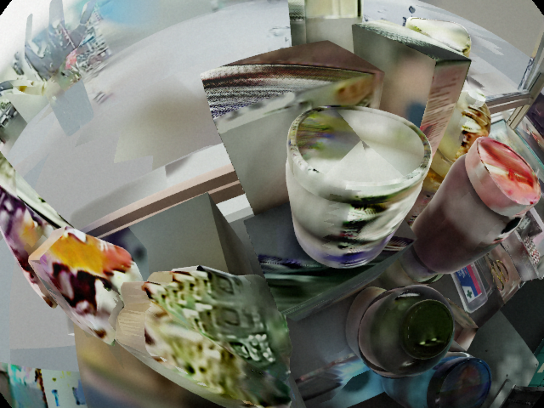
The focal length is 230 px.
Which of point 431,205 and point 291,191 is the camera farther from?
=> point 431,205
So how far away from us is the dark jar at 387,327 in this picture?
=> 0.216 m
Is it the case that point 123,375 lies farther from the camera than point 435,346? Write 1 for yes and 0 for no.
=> 1
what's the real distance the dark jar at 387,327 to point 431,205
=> 0.158 m
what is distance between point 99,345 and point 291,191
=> 0.379 m
